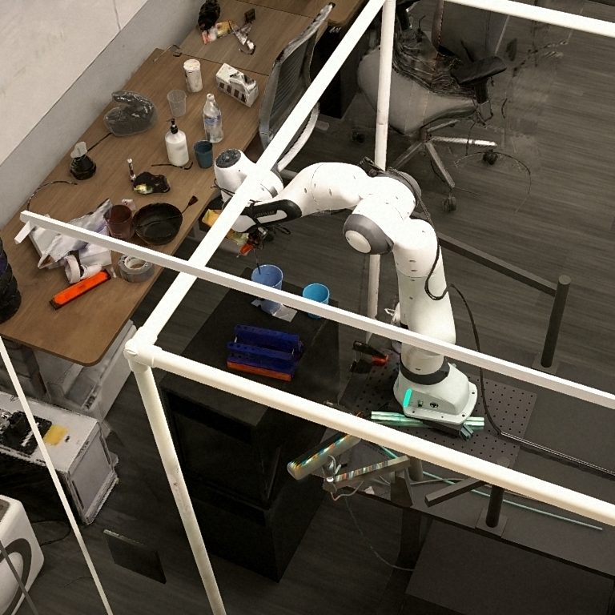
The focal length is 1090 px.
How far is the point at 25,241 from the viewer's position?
12.514 feet

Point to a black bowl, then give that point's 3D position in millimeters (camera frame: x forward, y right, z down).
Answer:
(155, 227), at (3830, -533, -282)

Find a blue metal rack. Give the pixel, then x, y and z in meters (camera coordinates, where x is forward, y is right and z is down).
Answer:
[263, 359], at (3.086, -0.126, 0.146)

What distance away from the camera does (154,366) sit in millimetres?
2047

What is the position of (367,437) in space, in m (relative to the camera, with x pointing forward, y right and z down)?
(1.916, 0.106, 0.228)

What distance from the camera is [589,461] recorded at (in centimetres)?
286.0

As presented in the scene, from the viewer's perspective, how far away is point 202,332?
10.504 feet

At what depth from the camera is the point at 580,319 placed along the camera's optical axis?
174.18 inches

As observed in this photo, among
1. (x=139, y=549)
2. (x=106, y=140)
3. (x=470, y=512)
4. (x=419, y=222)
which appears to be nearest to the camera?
(x=139, y=549)

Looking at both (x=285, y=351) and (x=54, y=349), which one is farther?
(x=54, y=349)

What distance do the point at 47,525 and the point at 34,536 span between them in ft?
0.90

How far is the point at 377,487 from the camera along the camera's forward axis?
2.83 m

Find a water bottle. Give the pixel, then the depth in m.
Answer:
(210, 119), 4.028 m

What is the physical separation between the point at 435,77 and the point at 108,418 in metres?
2.00

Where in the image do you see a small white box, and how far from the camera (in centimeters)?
(243, 90), 419.6 centimeters

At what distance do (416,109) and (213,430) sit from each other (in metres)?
2.00

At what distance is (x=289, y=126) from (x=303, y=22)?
2281 millimetres

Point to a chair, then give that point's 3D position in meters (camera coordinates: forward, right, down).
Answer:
[434,75], at (4.682, 0.545, -0.995)

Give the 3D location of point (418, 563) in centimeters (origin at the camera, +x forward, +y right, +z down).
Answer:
(343.7, 34.9, 80.6)

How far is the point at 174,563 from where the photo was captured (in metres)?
3.79

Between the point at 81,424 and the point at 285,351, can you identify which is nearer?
the point at 285,351

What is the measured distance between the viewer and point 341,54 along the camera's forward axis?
260.6cm
